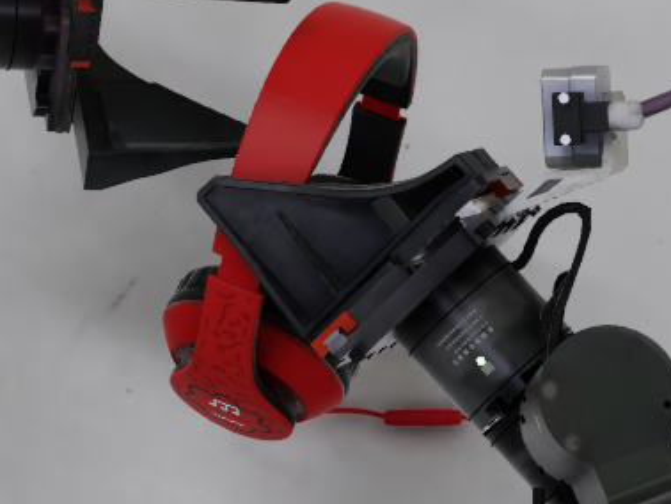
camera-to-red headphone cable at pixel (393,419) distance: 165 centimetres
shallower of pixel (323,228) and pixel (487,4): Pixel (323,228)
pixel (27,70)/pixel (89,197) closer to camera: Pixel (27,70)
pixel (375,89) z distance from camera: 154 centimetres
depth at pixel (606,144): 136 centimetres
